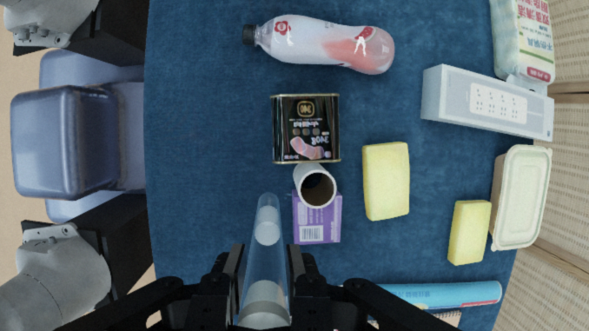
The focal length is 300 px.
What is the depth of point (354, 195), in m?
0.454
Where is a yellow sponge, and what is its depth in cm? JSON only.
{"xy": [380, 183], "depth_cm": 41.6}
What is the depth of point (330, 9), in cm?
41.4
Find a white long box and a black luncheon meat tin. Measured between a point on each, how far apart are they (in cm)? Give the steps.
White long box: pixel (488, 109), depth ≈ 36.9 cm
Black luncheon meat tin: pixel (309, 126), depth ≈ 39.2 cm
Offset in the image plane ≈ 27.4 cm
Depth offset = 39.2 − 36.9 = 2.3 cm
Straight-line distance = √(offset in the image plane² + depth offset²) = √(27.4² + 2.3²) = 27.5 cm
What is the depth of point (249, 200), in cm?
45.6
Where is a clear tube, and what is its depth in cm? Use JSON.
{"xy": [268, 238], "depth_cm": 17.4}
